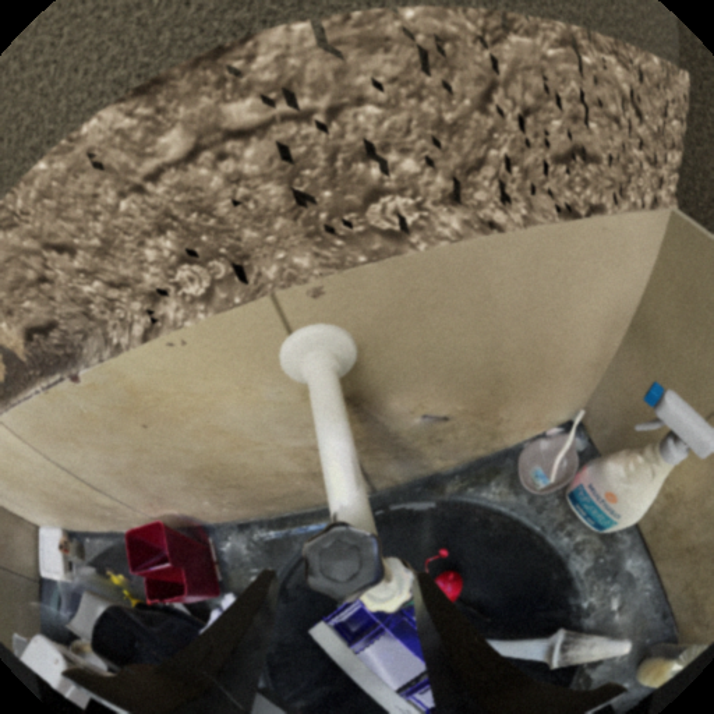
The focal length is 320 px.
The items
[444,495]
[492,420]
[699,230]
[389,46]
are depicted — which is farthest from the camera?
[444,495]

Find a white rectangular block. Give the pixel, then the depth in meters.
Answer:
(59, 561), 0.377 meters

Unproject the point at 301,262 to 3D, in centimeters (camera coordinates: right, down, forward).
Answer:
(-3.0, -5.2, 17.1)

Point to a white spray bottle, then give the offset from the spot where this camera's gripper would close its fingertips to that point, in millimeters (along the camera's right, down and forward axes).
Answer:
(617, 485), offset (295, 64, 162)

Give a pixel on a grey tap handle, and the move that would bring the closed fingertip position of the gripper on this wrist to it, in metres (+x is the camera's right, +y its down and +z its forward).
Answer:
(339, 552), offset (-0.002, -0.010, 0.005)

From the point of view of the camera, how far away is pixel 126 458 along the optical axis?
26.2 centimetres

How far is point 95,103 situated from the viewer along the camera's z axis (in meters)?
0.09

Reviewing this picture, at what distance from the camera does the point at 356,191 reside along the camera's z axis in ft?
0.49

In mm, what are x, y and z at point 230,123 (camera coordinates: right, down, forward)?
(-57, -105, 111)

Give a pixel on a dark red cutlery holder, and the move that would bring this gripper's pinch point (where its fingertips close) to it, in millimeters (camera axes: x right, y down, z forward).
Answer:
[175,578], offset (-268, 251, 253)

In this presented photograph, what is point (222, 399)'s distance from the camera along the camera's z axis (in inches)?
8.95

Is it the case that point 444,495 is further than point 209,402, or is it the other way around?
point 444,495

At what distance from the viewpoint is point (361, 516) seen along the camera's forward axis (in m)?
0.13

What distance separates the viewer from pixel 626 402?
0.31 metres

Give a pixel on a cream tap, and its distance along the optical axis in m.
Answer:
[321,366], 0.194 m

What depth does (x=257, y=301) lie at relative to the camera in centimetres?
17.5

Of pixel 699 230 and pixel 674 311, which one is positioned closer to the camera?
pixel 699 230

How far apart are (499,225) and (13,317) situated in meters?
0.34

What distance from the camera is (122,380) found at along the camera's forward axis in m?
0.19

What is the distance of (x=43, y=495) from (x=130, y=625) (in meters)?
0.25

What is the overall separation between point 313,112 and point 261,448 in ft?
0.89

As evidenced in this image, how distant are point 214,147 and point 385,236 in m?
0.10
